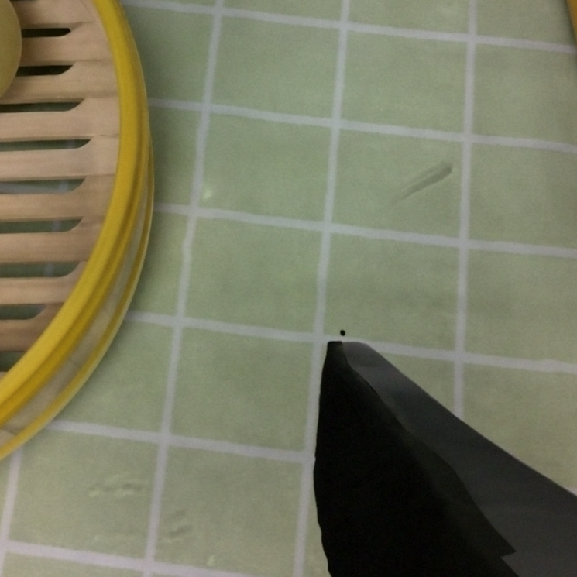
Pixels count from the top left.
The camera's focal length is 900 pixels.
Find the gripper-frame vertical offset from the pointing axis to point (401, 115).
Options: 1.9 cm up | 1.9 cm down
1.9 cm down

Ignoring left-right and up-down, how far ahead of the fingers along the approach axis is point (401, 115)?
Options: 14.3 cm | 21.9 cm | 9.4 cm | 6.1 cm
21.9 cm

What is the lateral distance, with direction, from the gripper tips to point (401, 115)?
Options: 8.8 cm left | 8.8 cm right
8.8 cm right

